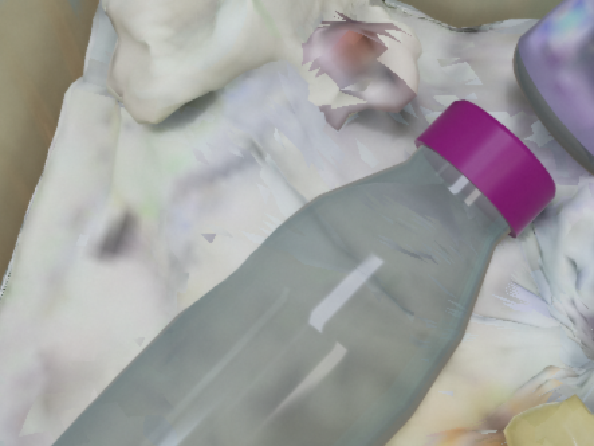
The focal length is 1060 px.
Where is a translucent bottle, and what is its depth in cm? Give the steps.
Location: (329, 329)
Edges: (227, 276), (390, 439)
Apparent size = sqrt((390 - 227)^2 + (439 - 276)^2) = 231 px
Actual size ≈ 5.3 cm
Depth = focal length * actual size / apparent size = 1060 * 5.3 / 231 = 24.3 cm
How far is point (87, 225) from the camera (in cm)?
28.3
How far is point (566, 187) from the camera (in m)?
0.274
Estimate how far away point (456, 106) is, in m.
0.265
